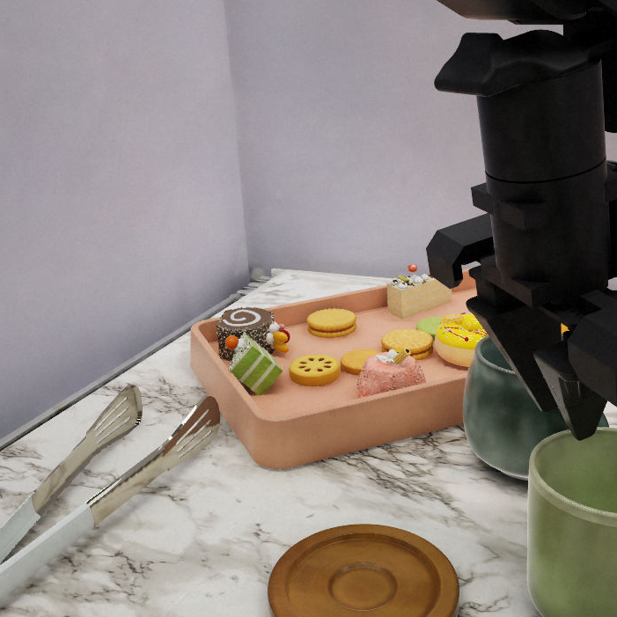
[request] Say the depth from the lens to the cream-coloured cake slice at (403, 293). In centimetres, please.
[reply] That's 81.2 cm.
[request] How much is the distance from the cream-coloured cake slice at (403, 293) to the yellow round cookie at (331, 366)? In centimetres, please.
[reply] I'd say 14.9 cm.
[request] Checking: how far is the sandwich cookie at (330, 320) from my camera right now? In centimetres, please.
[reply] Looks like 79.2 cm.
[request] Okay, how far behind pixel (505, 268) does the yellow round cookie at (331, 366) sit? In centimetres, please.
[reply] Around 29.8 cm, I think.
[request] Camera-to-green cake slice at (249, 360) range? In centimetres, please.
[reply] Depth: 67.5 cm.
